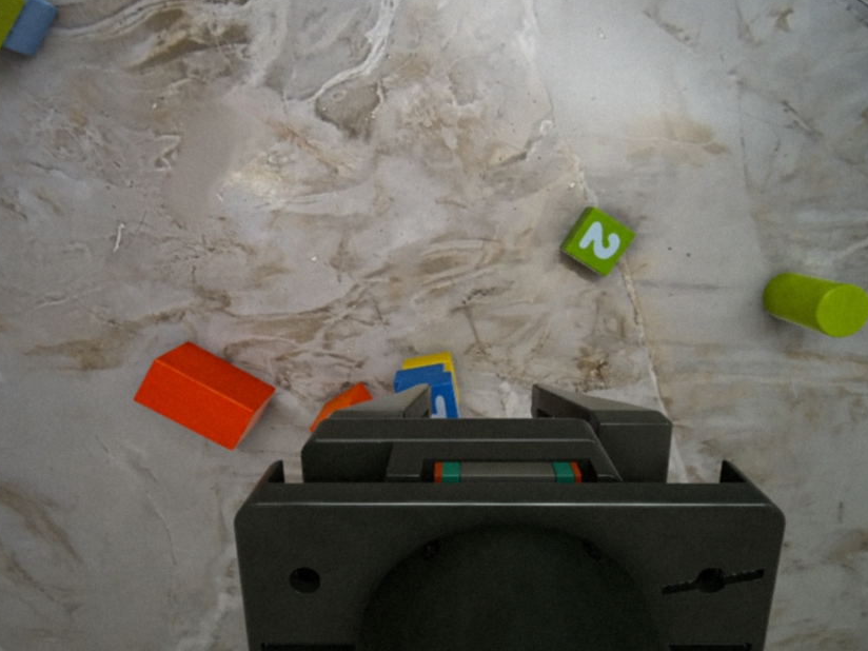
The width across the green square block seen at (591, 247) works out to 3.0 centimetres.
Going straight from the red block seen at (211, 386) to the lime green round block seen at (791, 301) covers 32.0 centimetres.
